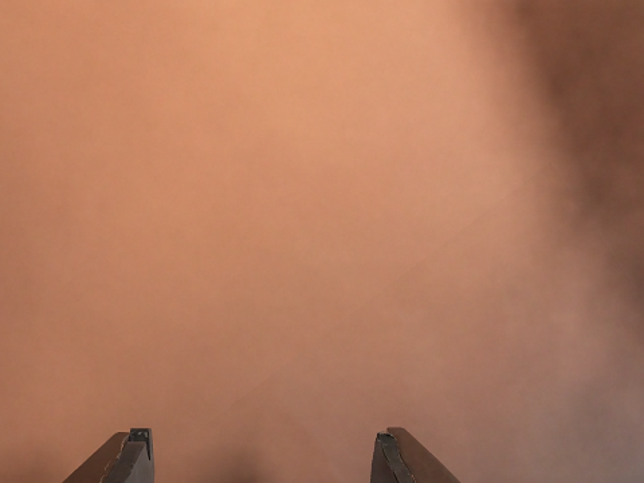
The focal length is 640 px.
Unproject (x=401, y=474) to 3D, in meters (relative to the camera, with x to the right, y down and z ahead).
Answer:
(0.010, 0.028, 0.078)

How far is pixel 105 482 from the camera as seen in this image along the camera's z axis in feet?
0.246

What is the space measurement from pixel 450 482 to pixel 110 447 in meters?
0.045

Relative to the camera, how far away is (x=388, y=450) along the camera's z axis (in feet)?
0.280

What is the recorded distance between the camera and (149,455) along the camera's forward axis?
3.61 inches

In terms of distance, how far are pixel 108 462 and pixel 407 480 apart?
38 mm

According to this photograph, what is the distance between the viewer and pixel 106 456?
0.270ft

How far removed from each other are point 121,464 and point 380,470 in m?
0.034

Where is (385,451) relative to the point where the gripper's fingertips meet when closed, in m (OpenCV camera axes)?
(0.017, -0.005, -0.010)

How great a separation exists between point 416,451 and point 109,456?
1.60 inches

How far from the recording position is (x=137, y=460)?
0.270ft

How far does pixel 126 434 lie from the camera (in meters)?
0.091

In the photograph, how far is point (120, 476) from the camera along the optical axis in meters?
0.077

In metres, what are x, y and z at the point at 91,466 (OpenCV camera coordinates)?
(-0.029, 0.028, 0.079)

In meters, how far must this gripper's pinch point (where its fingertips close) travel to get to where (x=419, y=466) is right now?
0.026

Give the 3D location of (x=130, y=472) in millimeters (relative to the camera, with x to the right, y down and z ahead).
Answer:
(-24, 29, 78)

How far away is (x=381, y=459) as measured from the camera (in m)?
0.086

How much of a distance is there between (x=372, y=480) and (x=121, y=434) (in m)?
0.037

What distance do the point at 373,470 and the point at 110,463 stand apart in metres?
0.037

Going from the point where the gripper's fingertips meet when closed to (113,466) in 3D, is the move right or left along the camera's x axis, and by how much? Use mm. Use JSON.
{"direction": "left", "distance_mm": 17}

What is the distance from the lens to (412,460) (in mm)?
83
